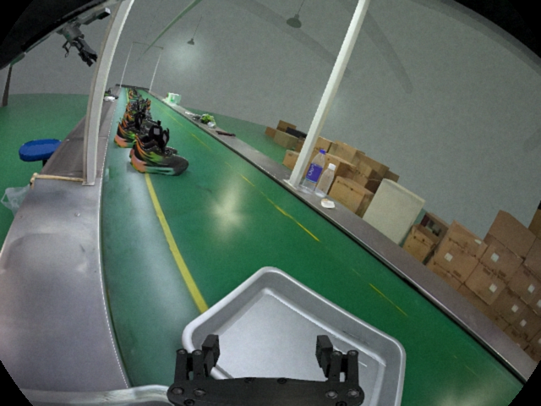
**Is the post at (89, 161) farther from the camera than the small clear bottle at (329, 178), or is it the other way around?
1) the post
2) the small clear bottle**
2) the small clear bottle

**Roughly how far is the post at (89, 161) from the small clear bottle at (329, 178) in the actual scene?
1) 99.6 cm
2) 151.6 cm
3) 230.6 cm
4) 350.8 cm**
1) 99.6 cm

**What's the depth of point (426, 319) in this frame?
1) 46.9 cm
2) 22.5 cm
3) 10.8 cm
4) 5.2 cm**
1) 46.9 cm

